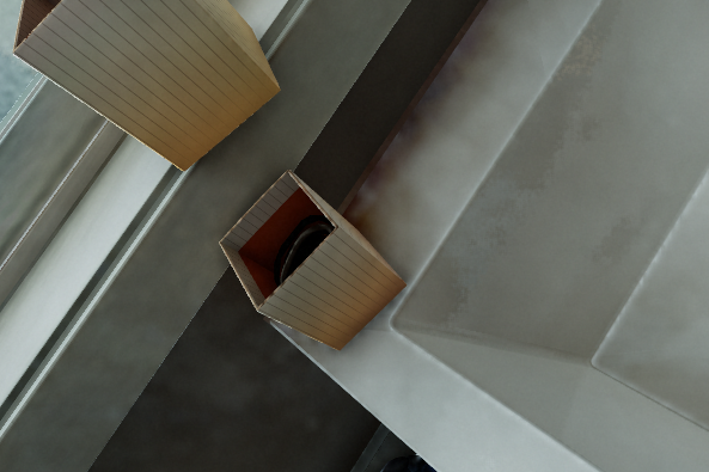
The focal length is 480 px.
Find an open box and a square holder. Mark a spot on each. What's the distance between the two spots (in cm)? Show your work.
Open box: pixel (91, 41), depth ≈ 20.1 cm
Square holder: pixel (330, 284), depth ≈ 27.4 cm
Offset in the image plane ≈ 14.3 cm
Depth offset = 27.4 - 20.1 = 7.3 cm
Total distance = √(offset in the image plane² + depth offset²) = √(14.3² + 7.3²) = 16.1 cm
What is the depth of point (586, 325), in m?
0.353
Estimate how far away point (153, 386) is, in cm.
32.1
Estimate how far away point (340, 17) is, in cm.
29.7
